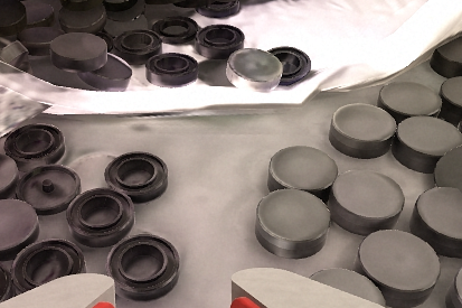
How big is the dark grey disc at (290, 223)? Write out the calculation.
True span ≈ 3.4 cm
Endpoints: (255, 220), (328, 227)
Span in the image = √((328 − 255)² + (227 − 220)²) = 73 px
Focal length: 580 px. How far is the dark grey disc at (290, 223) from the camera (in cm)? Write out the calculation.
Distance = focal length × true span ÷ span in the image = 580 × 3.4 ÷ 73 = 27.0 cm
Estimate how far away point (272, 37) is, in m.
0.41
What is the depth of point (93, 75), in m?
0.34
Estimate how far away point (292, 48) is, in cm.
37.7
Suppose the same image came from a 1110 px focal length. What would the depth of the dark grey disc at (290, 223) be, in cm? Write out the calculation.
Distance = focal length × true span ÷ span in the image = 1110 × 3.4 ÷ 73 = 51.7 cm
